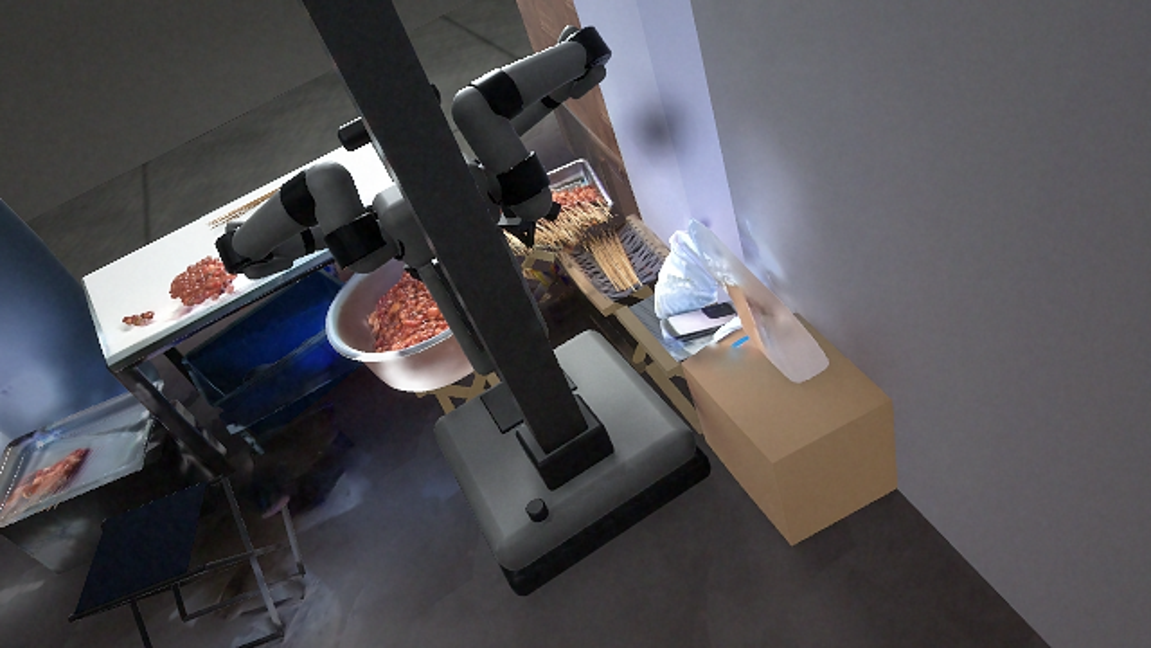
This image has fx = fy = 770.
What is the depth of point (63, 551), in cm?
207.2
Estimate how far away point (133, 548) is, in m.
1.647
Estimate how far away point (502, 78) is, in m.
1.312
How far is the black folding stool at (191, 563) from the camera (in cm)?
167.6
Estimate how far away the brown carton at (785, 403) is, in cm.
150.9
